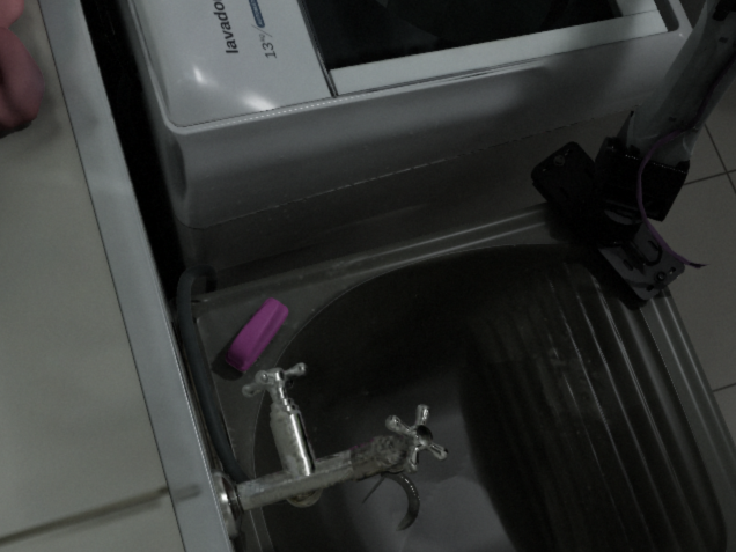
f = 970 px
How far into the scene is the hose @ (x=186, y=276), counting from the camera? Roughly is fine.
~1.06 m.
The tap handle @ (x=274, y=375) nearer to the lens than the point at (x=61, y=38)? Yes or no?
No.
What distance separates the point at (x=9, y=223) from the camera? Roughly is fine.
~0.54 m.
